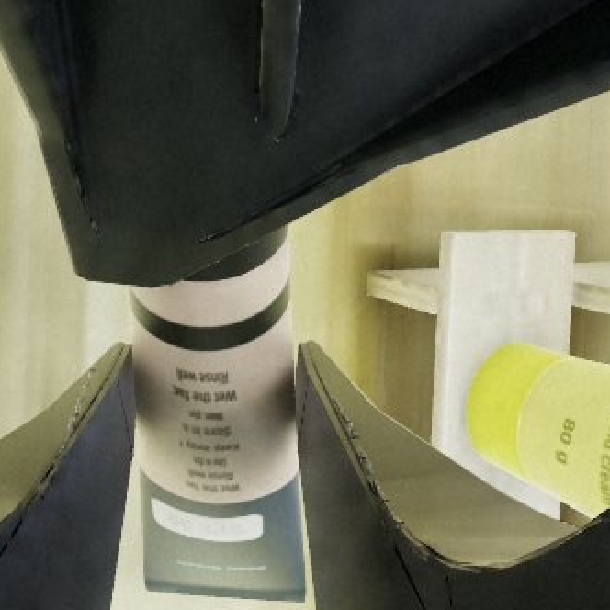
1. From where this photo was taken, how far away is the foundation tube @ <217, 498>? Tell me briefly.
Depth: 0.157 m.
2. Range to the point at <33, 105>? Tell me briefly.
0.078 m or so.
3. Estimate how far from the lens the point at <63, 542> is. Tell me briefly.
I'd say 0.098 m.
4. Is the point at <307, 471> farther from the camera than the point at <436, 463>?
yep
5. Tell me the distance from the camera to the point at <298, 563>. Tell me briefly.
Its depth is about 0.193 m.
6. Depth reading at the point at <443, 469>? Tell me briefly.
Close to 0.093 m.
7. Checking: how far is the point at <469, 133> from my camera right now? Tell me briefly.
That's 0.076 m.
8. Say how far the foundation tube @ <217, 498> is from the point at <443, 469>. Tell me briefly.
Estimated: 0.073 m.
